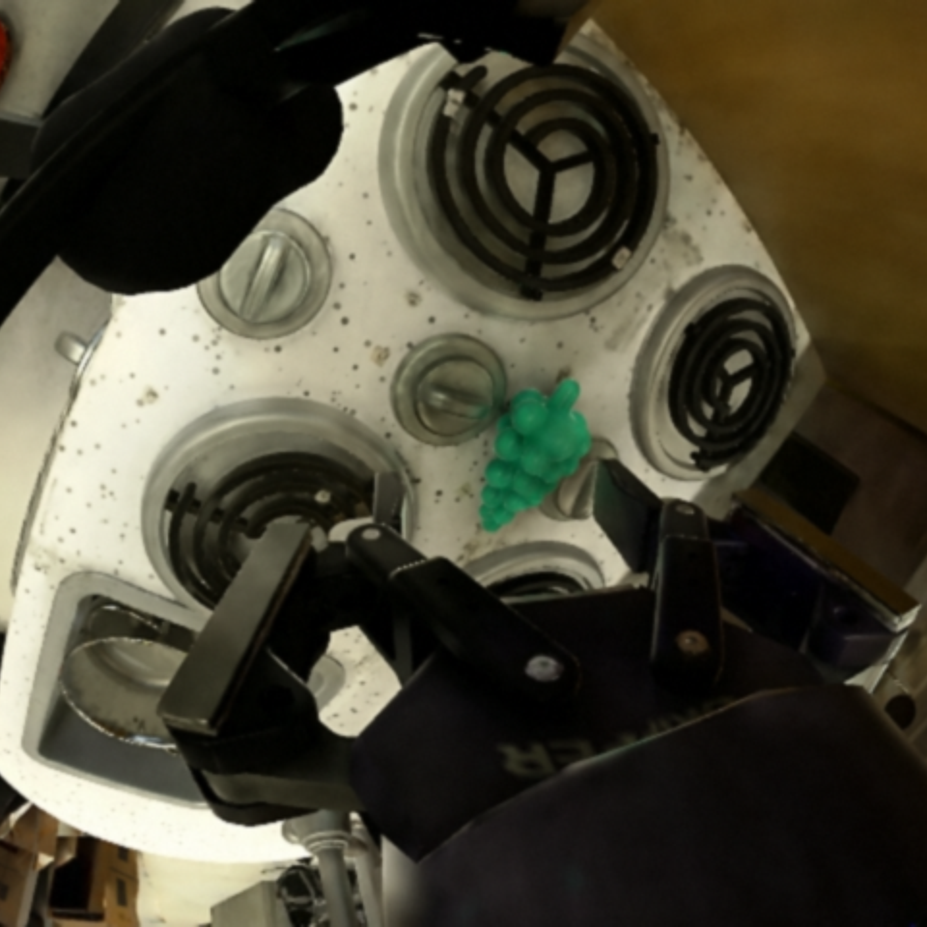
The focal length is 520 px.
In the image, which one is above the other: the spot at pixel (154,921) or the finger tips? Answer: In the image, the finger tips are above the spot at pixel (154,921).
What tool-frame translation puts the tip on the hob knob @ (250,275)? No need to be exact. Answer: The fingertips need to go 9 centimeters to the left, 7 centimeters up and 4 centimeters forward.
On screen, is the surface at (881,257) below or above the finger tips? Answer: The surface at (881,257) appears above the finger tips in the frame.
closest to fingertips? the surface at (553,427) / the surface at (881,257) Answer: The surface at (553,427) is nearest.
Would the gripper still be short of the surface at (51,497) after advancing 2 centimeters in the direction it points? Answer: yes
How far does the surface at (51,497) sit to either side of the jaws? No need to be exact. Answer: 20 centimeters to the left to line up with the surface at (51,497).
